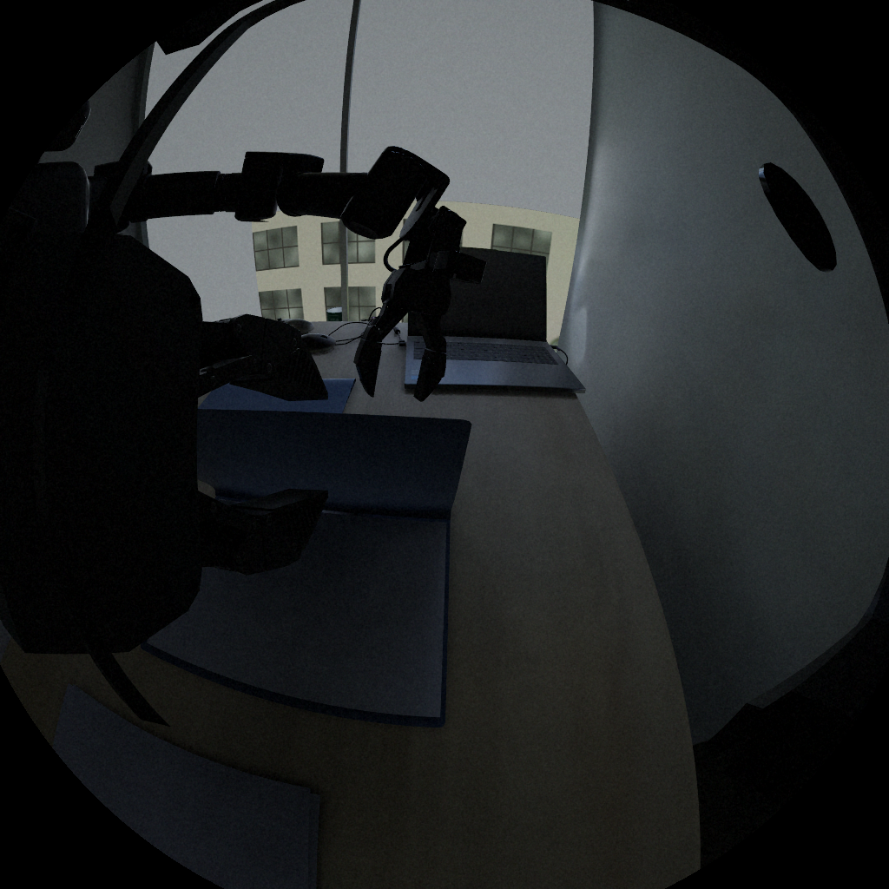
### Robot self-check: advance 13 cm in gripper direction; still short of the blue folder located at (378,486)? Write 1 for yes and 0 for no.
0

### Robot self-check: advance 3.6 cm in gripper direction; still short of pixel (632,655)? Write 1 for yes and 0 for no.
1

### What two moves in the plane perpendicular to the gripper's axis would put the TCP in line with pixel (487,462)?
13.5 cm right and 2.3 cm down

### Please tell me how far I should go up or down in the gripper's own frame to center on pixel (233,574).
13.6 cm down

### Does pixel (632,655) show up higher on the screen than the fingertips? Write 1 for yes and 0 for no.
0

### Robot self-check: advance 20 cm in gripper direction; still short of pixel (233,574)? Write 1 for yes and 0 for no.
0

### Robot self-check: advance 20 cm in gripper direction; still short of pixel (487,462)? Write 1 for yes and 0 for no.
1

